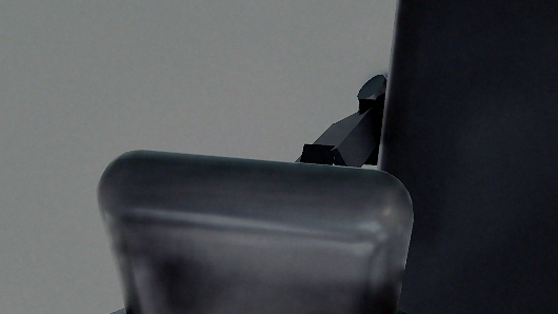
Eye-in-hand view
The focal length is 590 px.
Need the farther of the spot at pixel x=537, y=281 and the spot at pixel x=399, y=84 from the camera. Answer in a sentence. -> I think the spot at pixel x=537, y=281.
If you measured straight from the spot at pixel x=307, y=180 to the spot at pixel x=435, y=52 with a ruler, what would you get? Measure in inches. Tell me briefly. -> Close to 9.7 inches.
Q: distance between the spot at pixel x=399, y=84 and the spot at pixel x=203, y=249? Measure in inches. Tell me briefly. -> Estimated: 10.7 inches.
